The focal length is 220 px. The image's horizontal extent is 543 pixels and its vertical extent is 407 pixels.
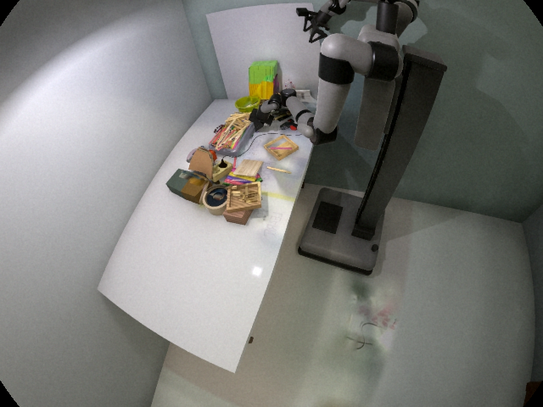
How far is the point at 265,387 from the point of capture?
3.223ft

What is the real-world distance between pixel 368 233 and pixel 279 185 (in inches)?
25.94

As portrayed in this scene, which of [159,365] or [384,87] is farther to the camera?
[159,365]

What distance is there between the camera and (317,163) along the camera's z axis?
153.3 centimetres

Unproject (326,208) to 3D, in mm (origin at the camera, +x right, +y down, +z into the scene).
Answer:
(344, 29, 1375)

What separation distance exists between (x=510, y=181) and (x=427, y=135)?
3.023ft

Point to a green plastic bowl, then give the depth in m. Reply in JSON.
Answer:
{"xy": [243, 100], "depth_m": 1.069}

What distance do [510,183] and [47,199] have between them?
2.58 meters

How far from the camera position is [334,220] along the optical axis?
1.32 metres

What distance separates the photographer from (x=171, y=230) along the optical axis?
773 mm

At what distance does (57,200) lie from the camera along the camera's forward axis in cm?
48.0

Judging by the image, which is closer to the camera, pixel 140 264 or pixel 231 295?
pixel 231 295

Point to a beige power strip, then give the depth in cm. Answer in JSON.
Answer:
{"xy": [219, 173], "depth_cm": 82.5}

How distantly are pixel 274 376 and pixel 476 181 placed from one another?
188.2 centimetres

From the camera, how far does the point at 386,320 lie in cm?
110.9

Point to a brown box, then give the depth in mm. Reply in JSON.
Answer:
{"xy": [237, 213], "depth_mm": 720}

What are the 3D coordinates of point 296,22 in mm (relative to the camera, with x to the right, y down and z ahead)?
(114, -822, 776)

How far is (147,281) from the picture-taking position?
2.181 ft

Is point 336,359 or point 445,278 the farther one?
point 445,278

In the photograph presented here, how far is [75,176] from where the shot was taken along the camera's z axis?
539 mm
